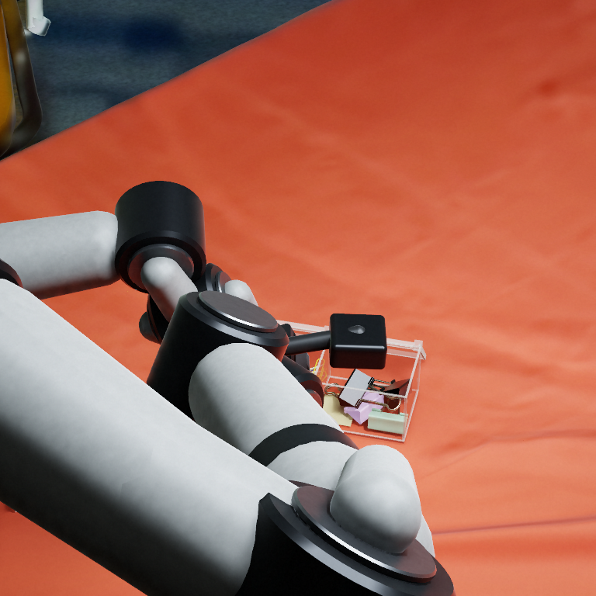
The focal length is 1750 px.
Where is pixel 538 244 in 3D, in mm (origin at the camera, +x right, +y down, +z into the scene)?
(231, -52, 1683)

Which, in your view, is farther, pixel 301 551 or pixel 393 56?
pixel 393 56

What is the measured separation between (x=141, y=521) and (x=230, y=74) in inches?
51.33

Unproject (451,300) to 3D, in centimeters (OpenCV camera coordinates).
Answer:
(14.1, 0.2, 161.3)

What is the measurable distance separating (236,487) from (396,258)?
1.006 meters

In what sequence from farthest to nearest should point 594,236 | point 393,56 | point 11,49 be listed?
1. point 11,49
2. point 393,56
3. point 594,236

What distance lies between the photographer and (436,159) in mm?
1797

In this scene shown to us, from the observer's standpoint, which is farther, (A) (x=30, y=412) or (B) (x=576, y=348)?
(B) (x=576, y=348)

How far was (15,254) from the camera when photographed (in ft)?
3.987

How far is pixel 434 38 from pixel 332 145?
25.4 cm

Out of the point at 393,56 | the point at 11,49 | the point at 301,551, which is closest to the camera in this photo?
the point at 301,551

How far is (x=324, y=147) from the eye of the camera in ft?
5.947

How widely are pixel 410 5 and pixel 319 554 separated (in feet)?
4.871

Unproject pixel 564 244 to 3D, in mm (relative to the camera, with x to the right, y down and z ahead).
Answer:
(256, -51, 1682)

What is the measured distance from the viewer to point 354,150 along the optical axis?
5.937ft

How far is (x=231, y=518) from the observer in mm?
662

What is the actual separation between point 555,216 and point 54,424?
1.105 meters

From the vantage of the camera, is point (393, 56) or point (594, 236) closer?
point (594, 236)

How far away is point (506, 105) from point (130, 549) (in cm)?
128.0

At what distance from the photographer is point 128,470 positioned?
26.35 inches

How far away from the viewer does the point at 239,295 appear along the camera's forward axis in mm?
1238

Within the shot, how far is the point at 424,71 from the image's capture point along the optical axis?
6.352ft

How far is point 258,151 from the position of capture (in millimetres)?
1806
